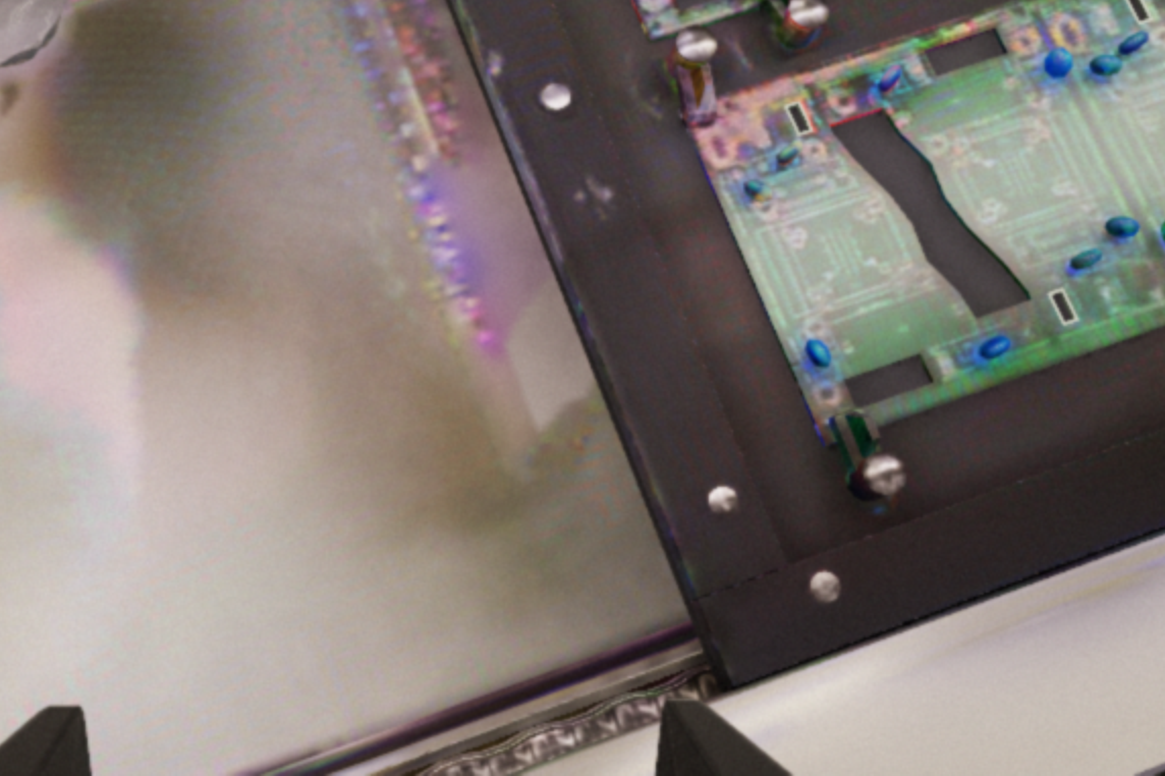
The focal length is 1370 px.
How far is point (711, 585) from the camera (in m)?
0.282
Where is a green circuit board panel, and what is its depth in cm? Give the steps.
Position in the image: (1003, 151)
Edge pixels: (931, 26), (1050, 366)
Span in pixels = √((1050 − 931)² + (366 − 26)²) = 360 px
Actual span ≈ 8.4 cm
Distance = focal length × actual span ÷ span in pixels = 1370 × 8.4 ÷ 360 = 32.0 cm
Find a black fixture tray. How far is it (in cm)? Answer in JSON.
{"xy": [557, 9], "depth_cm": 32.4}
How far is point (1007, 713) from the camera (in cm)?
27.6
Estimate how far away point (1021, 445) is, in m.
0.299
